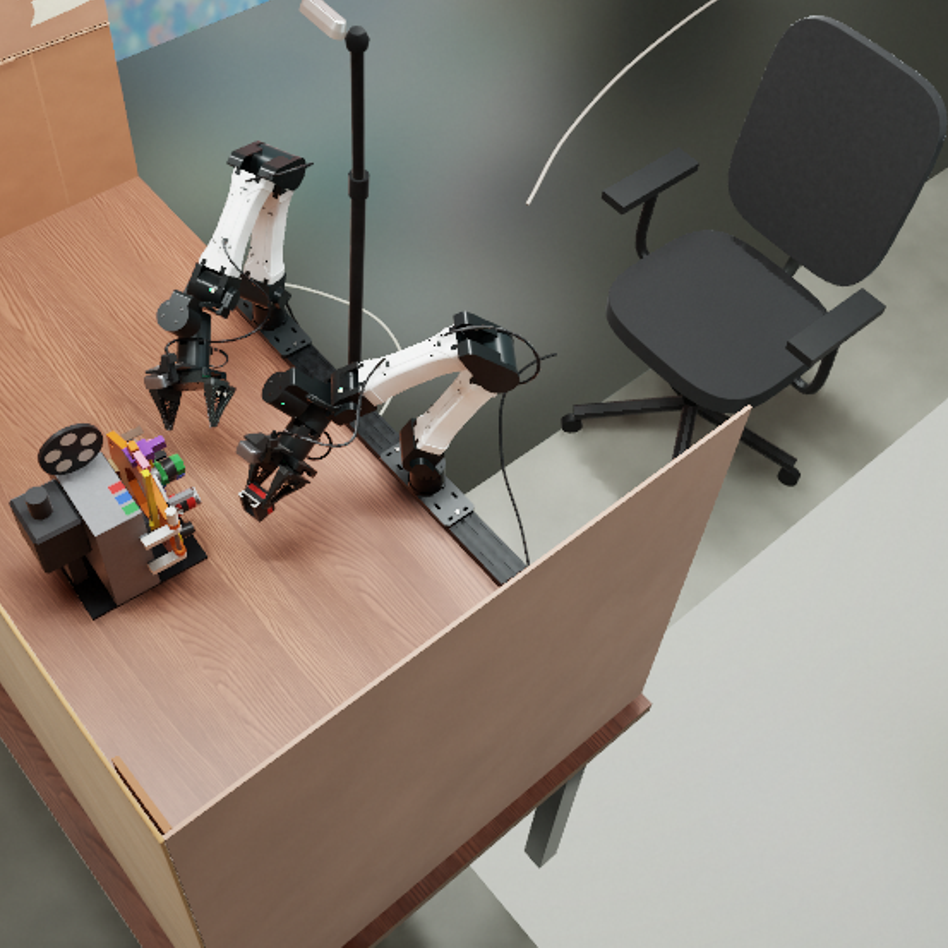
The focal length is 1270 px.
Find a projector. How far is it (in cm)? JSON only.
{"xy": [60, 513], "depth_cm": 199.5}
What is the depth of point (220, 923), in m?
1.399
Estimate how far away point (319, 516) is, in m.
2.293
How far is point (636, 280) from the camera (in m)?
3.099
